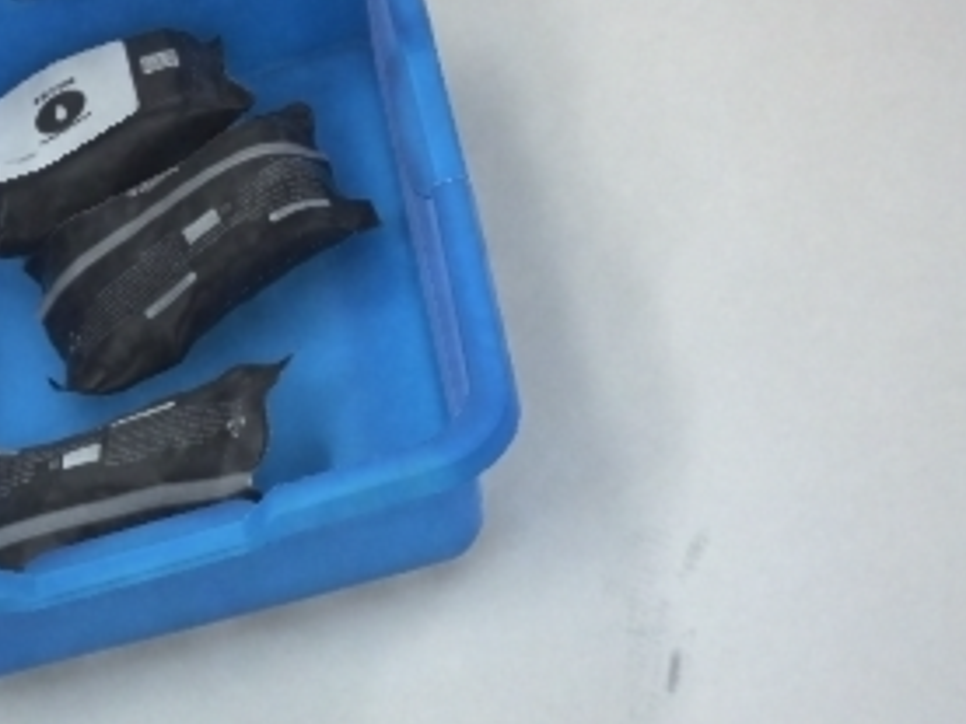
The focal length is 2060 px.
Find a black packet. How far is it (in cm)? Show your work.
Pixel: (211, 260)
Endpoints: (45, 335), (335, 172)
Apparent span = √((335 - 45)² + (335 - 172)²) = 333 px
True span ≈ 12.5 cm
Distance from the camera = focal length × true span / apparent span = 2060 × 12.5 / 333 = 77.3 cm
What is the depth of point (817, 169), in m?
0.717
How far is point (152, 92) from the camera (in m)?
0.788
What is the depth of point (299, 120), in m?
0.786
